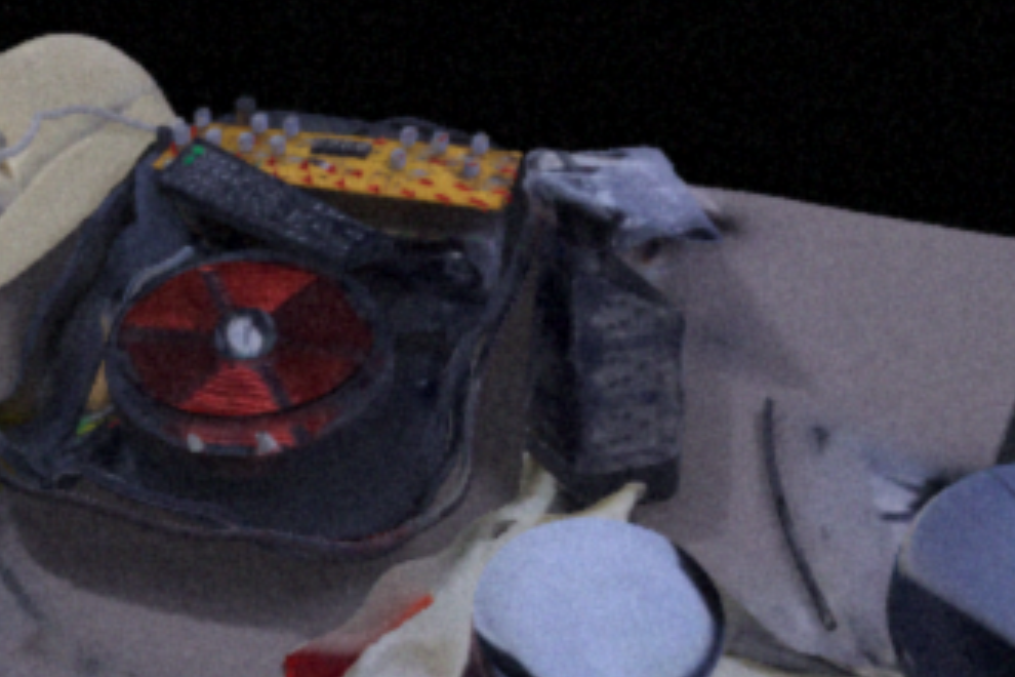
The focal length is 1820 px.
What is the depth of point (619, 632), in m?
0.96
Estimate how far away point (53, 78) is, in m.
1.51
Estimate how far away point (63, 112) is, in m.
1.42
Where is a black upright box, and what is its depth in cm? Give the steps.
Position in the image: (589, 376)
Edges: (529, 357), (685, 373)
Size in the image = √((685 - 529)² + (373 - 357)²) = 157 px
True size ≈ 10.8 cm
Distance = focal length × true size / size in the image = 1820 × 10.8 / 157 = 125.2 cm
